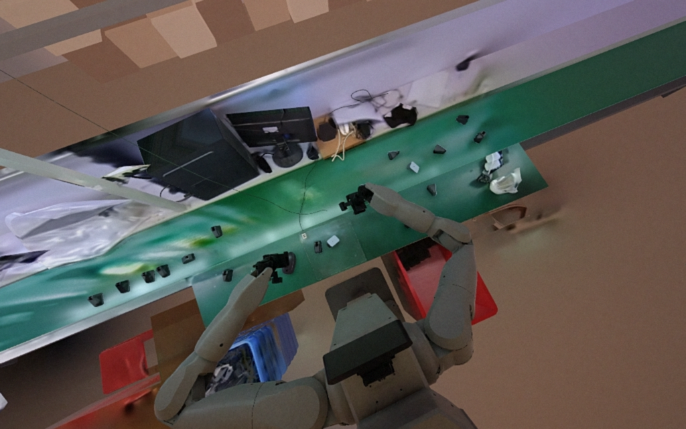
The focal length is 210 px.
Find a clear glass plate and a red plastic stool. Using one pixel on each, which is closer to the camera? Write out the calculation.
Clear glass plate: pixel (328, 262), depth: about 116.1 cm
Red plastic stool: pixel (130, 366), depth: about 136.7 cm
Comparison: 116.1 < 136.7
Closer: clear glass plate
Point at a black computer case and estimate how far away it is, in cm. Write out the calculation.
Position in the image: (224, 162)
Edge pixels: (177, 122), (215, 196)
Size in pixels = sqrt((215 - 177)^2 + (196 - 122)^2) = 83 px
Actual size: about 42.8 cm
Distance = focal length * actual size / size in pixels = 210 * 42.8 / 83 = 108.3 cm
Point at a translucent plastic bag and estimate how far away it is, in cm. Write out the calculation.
Position in the image: (86, 226)
Edge pixels: (89, 201), (100, 256)
Size in pixels = sqrt((100 - 89)^2 + (256 - 201)^2) = 56 px
Actual size: about 32.6 cm
Distance = focal length * actual size / size in pixels = 210 * 32.6 / 56 = 122.2 cm
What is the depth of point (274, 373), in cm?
124.5
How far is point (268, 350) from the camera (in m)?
1.274
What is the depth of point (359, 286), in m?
1.661
